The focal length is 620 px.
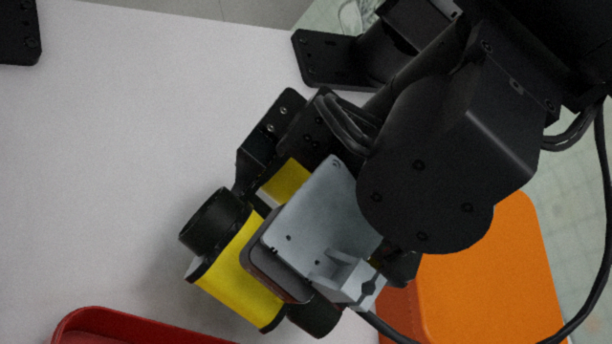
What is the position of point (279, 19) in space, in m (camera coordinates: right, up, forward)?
(-0.076, 0.440, 1.798)

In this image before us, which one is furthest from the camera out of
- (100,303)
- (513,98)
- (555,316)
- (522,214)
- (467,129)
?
(522,214)

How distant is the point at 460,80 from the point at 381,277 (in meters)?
0.104

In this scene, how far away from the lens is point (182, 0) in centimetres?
163.6

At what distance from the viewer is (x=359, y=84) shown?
689 millimetres

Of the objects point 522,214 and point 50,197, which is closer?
point 50,197

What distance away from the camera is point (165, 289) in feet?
1.583

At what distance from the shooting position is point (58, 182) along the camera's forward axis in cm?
47.6

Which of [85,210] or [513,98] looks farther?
[85,210]

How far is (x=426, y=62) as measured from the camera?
0.310 meters

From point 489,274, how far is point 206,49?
346 millimetres

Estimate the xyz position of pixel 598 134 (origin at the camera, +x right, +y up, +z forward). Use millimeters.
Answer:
(169, 22, 361)

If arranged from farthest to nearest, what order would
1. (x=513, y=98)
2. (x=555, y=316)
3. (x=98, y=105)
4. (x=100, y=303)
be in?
(x=555, y=316)
(x=98, y=105)
(x=100, y=303)
(x=513, y=98)

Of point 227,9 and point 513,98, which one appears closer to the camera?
point 513,98

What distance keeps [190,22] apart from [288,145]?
315 mm

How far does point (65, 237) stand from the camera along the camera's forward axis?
1.510 ft

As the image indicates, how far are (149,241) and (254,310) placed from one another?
0.144m

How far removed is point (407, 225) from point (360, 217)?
0.075 m

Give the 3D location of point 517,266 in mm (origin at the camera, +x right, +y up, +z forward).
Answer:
(207, -92, 608)

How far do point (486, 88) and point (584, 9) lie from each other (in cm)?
5.6

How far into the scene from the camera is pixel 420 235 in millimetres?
265

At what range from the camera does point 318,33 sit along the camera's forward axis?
0.691 metres

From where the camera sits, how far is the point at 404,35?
626 millimetres
